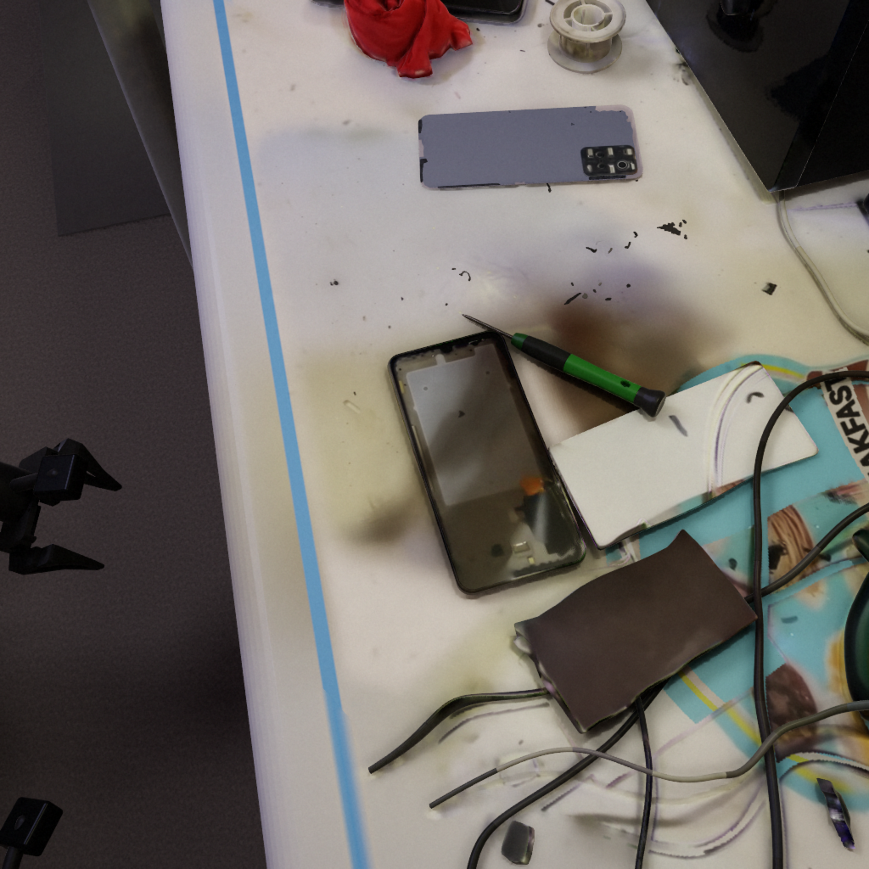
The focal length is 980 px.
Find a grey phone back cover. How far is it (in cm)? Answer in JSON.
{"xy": [507, 142], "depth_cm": 71.7}
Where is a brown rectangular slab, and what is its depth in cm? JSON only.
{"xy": [673, 612], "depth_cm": 54.0}
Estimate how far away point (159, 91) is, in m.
1.110
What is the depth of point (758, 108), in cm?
66.0
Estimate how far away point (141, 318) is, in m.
1.528
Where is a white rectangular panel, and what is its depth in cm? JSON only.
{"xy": [716, 432], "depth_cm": 59.9}
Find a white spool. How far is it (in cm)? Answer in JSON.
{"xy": [587, 45], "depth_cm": 73.5}
